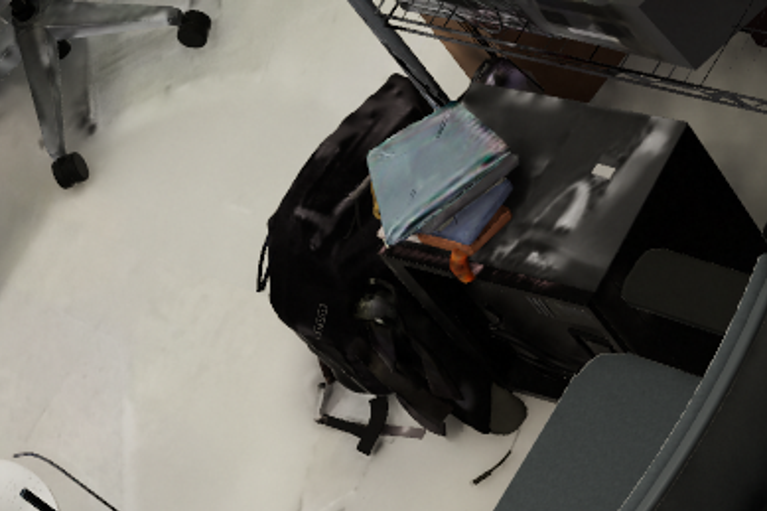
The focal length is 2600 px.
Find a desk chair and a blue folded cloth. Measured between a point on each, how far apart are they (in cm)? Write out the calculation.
Desk chair: at (28, 40), depth ≈ 535.4 cm
Blue folded cloth: at (468, 218), depth ≈ 399.6 cm
Gap in the image plane ≈ 89.2 cm
Depth gap = 535.4 − 399.6 = 135.8 cm
Distance = √(gap in the image plane² + depth gap²) = √(89.2² + 135.8²) = 162.5 cm
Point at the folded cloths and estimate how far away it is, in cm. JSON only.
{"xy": [407, 192], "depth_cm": 403.5}
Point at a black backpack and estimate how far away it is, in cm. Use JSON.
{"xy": [409, 340], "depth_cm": 428.2}
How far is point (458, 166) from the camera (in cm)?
401.3
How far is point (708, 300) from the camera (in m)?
3.46
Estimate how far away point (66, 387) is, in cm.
502.2
